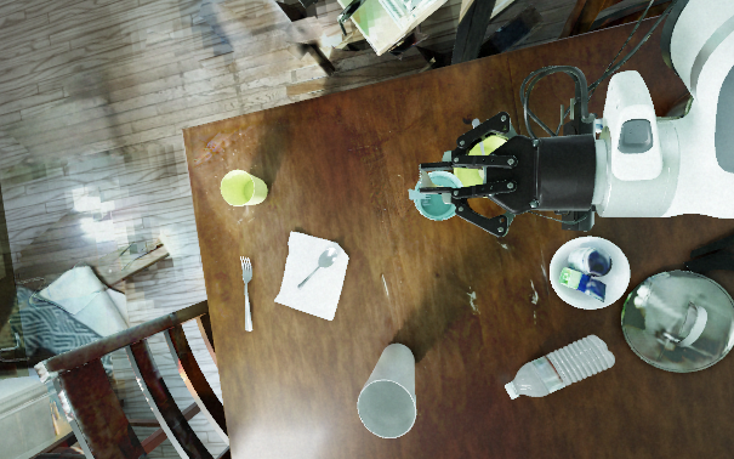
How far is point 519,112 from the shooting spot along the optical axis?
0.709 metres

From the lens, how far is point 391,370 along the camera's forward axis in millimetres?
603

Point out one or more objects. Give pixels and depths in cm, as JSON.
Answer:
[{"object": "glass pot lid", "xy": [705, 312], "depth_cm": 62.4}, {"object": "chair", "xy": [91, 420], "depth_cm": 70.8}, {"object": "clear water bottle", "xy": [550, 367], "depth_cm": 66.1}, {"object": "pale grey cup", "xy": [396, 415], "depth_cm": 61.7}, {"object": "lime green cup", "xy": [239, 182], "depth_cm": 78.4}, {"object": "white napkin", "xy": [328, 281], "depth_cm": 78.0}]

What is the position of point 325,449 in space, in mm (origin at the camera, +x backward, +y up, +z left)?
(-793, -500, 94)

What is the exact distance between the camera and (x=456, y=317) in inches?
29.08

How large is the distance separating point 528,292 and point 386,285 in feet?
0.949

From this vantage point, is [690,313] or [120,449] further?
[120,449]

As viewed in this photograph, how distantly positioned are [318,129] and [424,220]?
1.016 feet

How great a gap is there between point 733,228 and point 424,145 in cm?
58.9

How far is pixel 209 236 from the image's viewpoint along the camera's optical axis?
2.717 feet

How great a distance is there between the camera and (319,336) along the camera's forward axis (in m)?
0.789

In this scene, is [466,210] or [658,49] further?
[658,49]

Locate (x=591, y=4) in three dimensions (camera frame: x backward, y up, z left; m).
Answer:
(-0.657, 0.421, -0.419)

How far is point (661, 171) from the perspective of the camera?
293 millimetres

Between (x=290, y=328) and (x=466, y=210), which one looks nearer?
(x=466, y=210)

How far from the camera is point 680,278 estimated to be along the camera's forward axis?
0.659 meters

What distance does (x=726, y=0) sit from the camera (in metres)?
0.267

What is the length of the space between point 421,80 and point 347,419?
0.758 m
